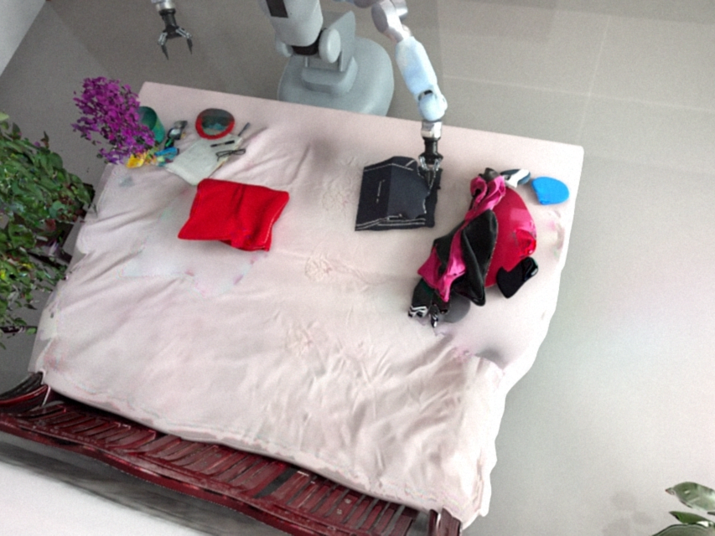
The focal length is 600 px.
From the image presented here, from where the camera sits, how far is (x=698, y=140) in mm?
2784

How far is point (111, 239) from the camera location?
8.398 ft

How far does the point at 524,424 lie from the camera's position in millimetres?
2457

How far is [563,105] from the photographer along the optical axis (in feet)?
9.82

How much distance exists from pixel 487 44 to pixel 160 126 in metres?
1.77

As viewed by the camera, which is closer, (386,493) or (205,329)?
(386,493)

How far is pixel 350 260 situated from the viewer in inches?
92.23

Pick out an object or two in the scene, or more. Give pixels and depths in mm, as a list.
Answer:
- folded dark garment [410,194]: 2298 mm
- potted rubber plant [695,493]: 1797 mm
- folded red garment [238,208]: 2426 mm

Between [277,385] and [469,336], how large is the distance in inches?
28.72

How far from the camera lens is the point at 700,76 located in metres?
2.91

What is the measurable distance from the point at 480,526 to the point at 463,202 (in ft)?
4.21

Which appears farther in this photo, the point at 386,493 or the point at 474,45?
the point at 474,45

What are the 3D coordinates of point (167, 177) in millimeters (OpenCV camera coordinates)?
(-830, -394, 2642)

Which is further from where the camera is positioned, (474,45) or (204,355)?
(474,45)

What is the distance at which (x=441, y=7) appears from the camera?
3387 mm

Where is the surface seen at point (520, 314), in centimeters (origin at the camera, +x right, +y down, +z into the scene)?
(58.6, 16.7, 211.6)

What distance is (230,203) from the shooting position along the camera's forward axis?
96.12 inches

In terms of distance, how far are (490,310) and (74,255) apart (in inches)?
68.63
